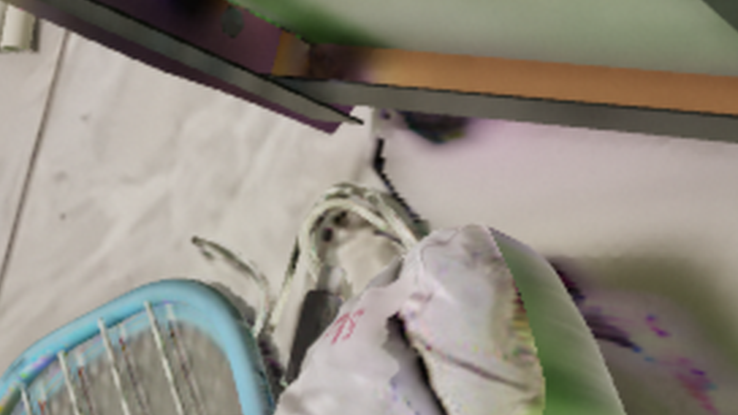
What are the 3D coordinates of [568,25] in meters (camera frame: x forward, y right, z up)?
(0.456, 0.066, 0.061)

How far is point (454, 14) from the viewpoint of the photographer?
1.576 feet

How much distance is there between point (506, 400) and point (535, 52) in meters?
0.134

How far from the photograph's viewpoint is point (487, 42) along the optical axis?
1.661ft

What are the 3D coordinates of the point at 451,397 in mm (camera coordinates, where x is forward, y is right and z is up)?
(448, 27, -62)

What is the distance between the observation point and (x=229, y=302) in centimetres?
66.6

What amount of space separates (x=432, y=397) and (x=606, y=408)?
7.0cm

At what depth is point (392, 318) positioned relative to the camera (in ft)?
1.560

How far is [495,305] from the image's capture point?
0.462 m

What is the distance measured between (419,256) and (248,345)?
0.602ft

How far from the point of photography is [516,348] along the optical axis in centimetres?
45.1

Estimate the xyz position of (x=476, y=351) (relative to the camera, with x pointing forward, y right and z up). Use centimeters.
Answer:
(45.8, 3.6, -4.8)

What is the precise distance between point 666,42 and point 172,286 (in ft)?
1.050

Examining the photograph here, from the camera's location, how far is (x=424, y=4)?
477 mm

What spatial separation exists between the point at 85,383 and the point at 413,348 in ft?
0.961

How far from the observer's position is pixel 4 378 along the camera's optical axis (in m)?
0.732

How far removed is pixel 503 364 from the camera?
453 millimetres
